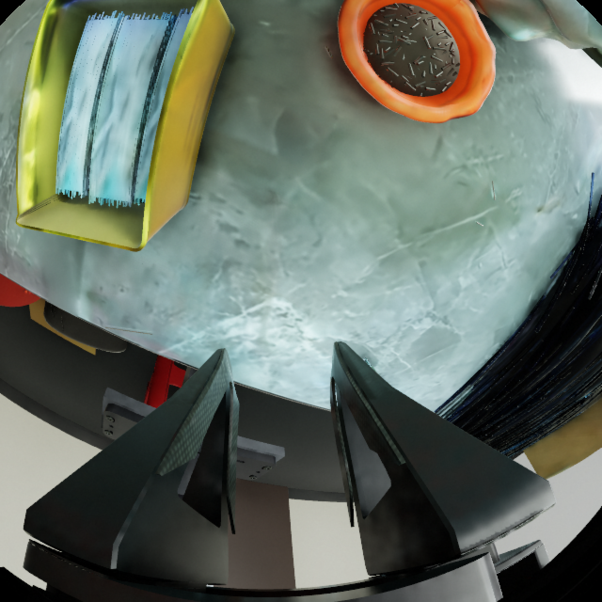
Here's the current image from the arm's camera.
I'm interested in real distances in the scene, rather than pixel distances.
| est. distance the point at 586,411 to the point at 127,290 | 0.715 m |
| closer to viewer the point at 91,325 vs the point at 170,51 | The point at 170,51 |
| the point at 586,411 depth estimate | 0.306 m |
